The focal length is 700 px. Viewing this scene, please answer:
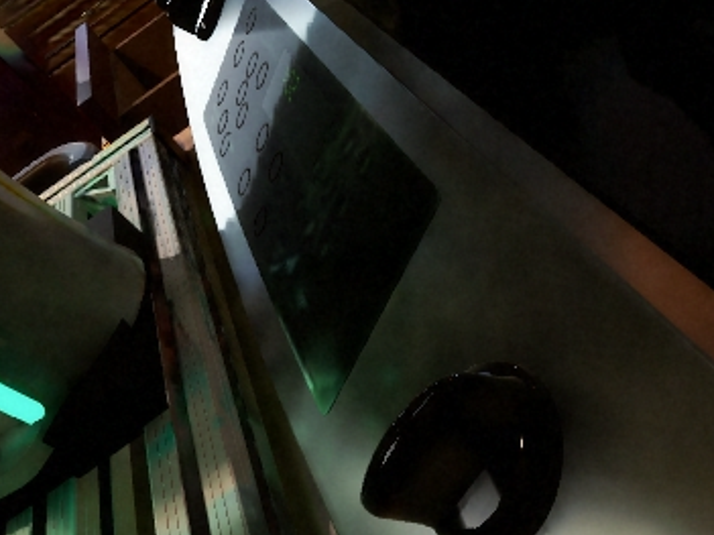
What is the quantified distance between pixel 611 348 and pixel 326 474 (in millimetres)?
124

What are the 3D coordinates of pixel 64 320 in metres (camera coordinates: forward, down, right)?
(0.330, 0.025, -0.126)

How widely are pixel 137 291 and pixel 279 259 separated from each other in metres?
0.09

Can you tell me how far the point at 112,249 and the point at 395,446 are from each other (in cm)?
26.6

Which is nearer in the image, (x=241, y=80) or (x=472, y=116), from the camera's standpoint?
(x=472, y=116)

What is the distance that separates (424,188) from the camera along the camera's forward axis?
22.5 centimetres

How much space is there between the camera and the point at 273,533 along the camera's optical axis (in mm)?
271

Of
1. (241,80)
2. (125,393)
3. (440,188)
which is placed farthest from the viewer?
(241,80)

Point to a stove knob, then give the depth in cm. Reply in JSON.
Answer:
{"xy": [491, 487], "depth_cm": 14.8}

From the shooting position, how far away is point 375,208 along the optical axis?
25.0 cm

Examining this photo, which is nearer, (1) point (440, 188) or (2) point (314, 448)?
(1) point (440, 188)

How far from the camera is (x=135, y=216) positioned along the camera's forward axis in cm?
48.3

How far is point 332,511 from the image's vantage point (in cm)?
22.4

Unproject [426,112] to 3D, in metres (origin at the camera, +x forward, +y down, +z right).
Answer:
(0.237, -0.050, 0.024)

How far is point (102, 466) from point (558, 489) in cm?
28.4

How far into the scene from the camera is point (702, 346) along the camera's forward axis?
4.84 inches

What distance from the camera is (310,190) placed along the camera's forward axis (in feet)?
1.01

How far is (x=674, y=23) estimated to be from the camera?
20.4 cm
